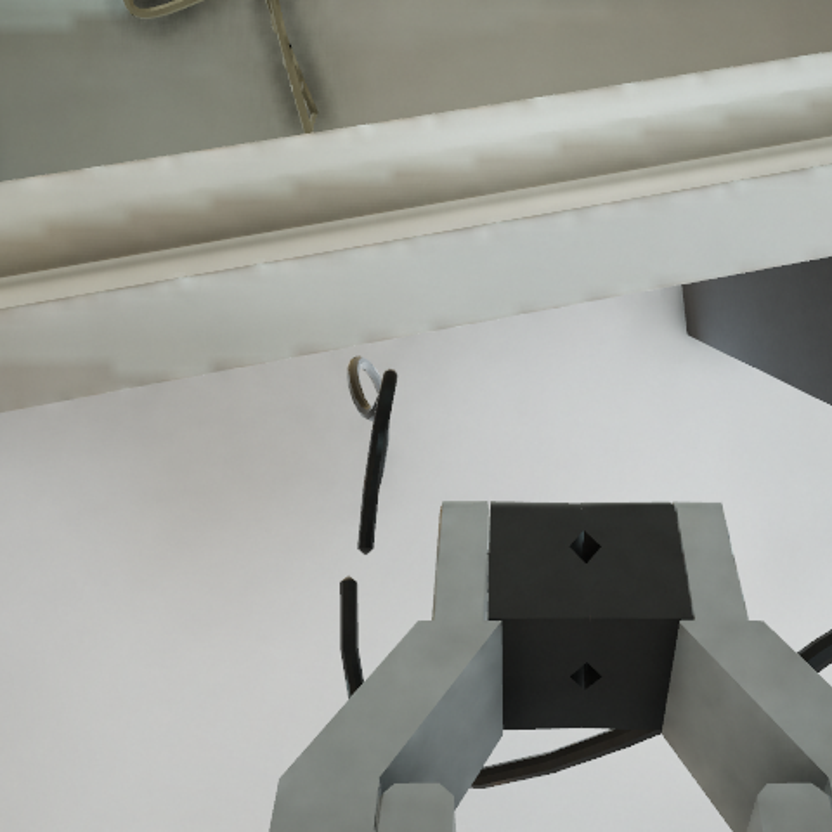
Operator: How far should you strafe to line up with the point at (304, 340)?
Robot: Roughly 3.4 centimetres to the left.
Operator: How far should you strafe to line up with the point at (96, 286)?
Robot: It comes to 6.2 centimetres to the left.
Operator: What's the range from the camera to the point at (304, 340)?
Robot: It's about 13.9 centimetres away.
